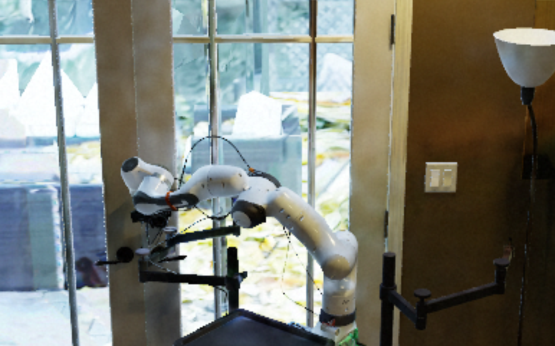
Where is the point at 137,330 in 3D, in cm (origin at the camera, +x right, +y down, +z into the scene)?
(-54.0, 61.0, 413.0)

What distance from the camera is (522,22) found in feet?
12.362

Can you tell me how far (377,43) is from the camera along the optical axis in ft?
12.413

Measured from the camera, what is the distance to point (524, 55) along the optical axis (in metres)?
3.348

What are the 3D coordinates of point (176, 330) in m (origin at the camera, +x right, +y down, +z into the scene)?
(-0.391, 0.611, 4.133)

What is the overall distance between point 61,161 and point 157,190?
0.464 meters

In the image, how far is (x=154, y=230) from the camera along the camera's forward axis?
3995mm

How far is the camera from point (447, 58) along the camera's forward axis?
3.804 meters

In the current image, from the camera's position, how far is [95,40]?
3.761 m

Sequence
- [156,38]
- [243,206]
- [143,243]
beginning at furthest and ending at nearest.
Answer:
[143,243]
[156,38]
[243,206]

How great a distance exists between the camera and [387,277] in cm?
311.0

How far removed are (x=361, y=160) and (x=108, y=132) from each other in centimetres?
92.4

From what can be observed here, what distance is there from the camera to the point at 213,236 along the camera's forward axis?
374.0 cm

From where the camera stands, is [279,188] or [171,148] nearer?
[279,188]

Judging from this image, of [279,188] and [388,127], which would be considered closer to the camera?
[279,188]

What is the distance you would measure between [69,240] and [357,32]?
131.5cm

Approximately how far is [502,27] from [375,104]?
1.705ft
